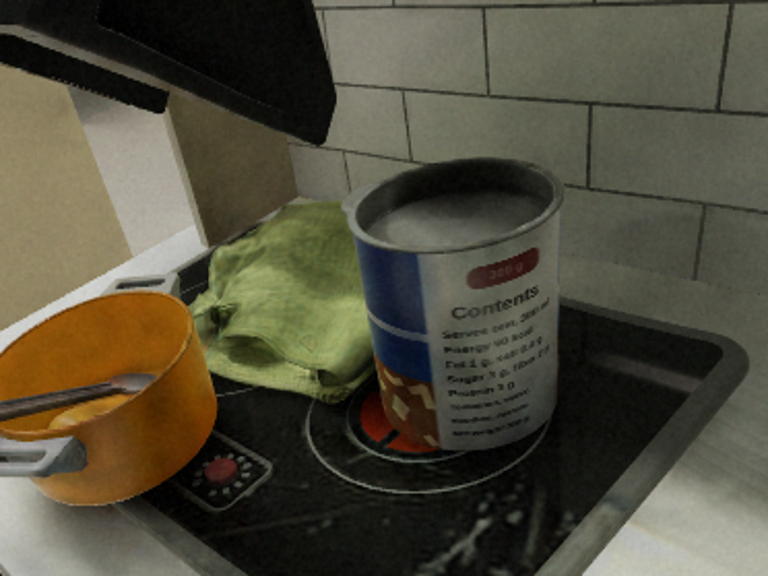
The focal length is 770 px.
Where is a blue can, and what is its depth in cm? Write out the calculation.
Position in the image: (457, 395)
Edges: (373, 349), (559, 323)
Size in the image = √((559 − 373)² + (349 − 323)²) = 188 px
Real size ≈ 6.0 cm
Distance from the camera = focal length × real size ÷ size in the image = 770 × 6.0 ÷ 188 = 24.6 cm
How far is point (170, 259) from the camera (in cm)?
45.4
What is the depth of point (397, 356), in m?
0.252
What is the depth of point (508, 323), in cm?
23.2
